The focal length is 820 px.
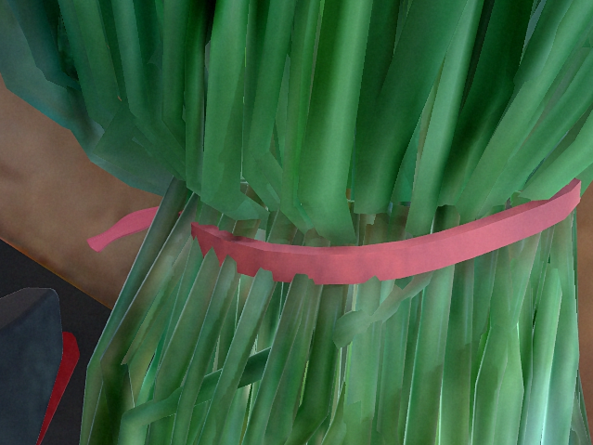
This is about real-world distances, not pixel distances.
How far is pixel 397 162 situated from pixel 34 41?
0.06 metres

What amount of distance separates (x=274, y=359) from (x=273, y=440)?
0.01 metres

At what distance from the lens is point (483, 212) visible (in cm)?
12.2

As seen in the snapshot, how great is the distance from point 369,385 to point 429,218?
25 millimetres

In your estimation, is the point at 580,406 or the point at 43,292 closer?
the point at 43,292

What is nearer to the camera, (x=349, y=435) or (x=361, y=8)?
(x=361, y=8)

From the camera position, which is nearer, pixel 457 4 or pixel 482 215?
pixel 457 4

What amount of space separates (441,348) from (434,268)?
0.042 feet

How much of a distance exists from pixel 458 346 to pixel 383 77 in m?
0.05

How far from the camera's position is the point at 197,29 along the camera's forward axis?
0.342 feet

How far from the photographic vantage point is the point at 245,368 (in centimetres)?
12.2

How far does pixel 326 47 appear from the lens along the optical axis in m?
0.10

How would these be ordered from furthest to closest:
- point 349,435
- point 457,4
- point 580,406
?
point 580,406 → point 349,435 → point 457,4

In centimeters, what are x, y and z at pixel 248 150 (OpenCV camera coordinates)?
(-0.6, -1.0, 11.1)

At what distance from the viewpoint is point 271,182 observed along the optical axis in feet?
0.37

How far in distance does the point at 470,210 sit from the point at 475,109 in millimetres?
18

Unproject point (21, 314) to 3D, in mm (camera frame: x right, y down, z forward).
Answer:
(-33, 11, 98)

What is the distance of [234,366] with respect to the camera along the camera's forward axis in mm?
118

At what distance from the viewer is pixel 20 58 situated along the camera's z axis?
0.415ft

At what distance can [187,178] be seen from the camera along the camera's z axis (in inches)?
4.61

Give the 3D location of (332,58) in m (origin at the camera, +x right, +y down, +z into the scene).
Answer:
(0.004, -0.019, 0.098)

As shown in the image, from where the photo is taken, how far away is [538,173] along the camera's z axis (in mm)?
125

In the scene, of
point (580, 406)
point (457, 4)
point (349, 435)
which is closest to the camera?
point (457, 4)
